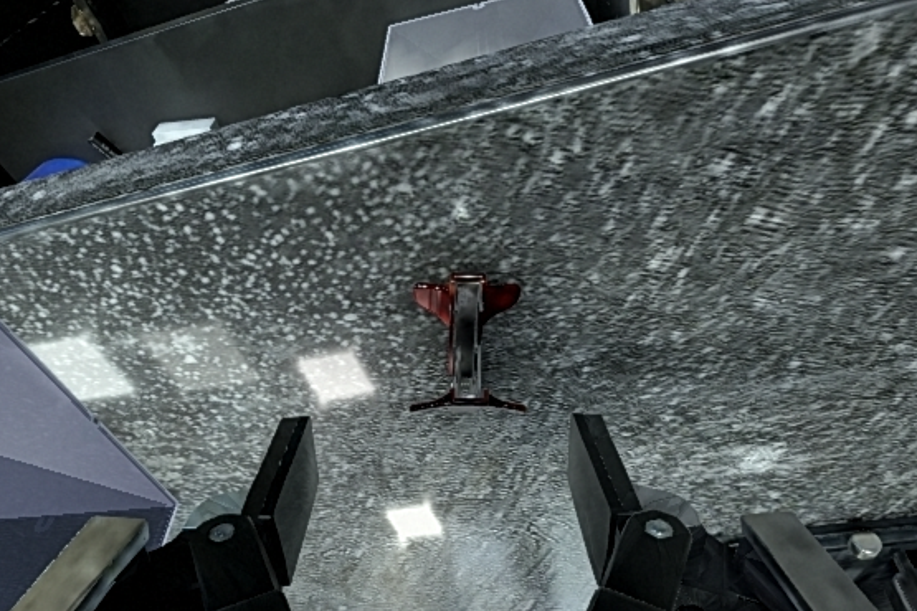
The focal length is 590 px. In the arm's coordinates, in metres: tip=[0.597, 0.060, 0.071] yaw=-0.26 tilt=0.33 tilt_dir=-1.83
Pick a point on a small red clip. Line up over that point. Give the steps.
Small red clip: pixel (461, 317)
Where the gripper would land: (444, 295)
Offset right in the image ≈ 0.006 m
Offset up in the image ≈ -0.011 m
Image right, in the arm's axes = (cos(yaw), sin(yaw)) = (cos(-0.26), sin(-0.26)) = (0.966, -0.257)
Image up, in the arm's axes = (-sin(yaw), cos(yaw)) = (0.257, 0.966)
Move = offset right × image right + offset up × image up = 0.006 × (0.966, -0.257) + (-0.011) × (0.257, 0.966) = (0.003, -0.012) m
Target = tip + move = (0.597, 0.060) + (0.003, -0.012) = (0.600, 0.048) m
Length of the move = √(0.003² + (-0.012)²) = 0.012 m
Lined up already (within 0.02 m)? 0.012 < 0.02, so yes
